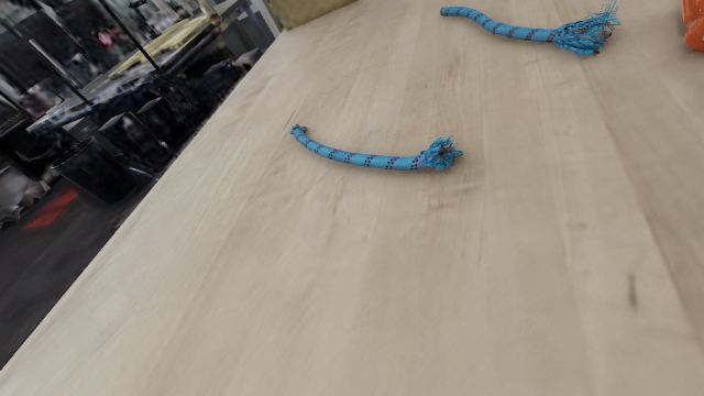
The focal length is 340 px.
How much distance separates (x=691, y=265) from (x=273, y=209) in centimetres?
31.4

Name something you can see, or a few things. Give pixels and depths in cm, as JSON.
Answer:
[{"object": "blue rope", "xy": [573, 36], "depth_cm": 31.4}]

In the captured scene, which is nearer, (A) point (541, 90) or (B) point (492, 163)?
(B) point (492, 163)

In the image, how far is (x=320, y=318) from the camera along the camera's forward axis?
240 millimetres

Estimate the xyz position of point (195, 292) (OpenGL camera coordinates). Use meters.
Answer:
(-0.146, -0.088, -0.320)

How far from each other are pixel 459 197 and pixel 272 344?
0.571 feet

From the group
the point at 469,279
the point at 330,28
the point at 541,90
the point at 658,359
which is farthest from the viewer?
the point at 330,28

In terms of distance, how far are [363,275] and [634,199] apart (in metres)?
0.174

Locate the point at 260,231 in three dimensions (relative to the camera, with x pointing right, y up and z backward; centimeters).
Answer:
(-9.1, -3.3, -34.1)

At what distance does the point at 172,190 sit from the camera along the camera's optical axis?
1.657 feet

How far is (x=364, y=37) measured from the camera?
60.5cm

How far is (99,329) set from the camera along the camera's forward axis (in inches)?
13.54

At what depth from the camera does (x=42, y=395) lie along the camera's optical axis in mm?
311

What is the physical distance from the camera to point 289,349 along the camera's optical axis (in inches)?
9.19

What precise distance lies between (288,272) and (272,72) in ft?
1.771

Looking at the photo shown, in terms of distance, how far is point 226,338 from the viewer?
0.265 meters

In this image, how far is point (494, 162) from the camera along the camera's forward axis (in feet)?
0.889

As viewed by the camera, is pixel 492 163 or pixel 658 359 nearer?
pixel 658 359
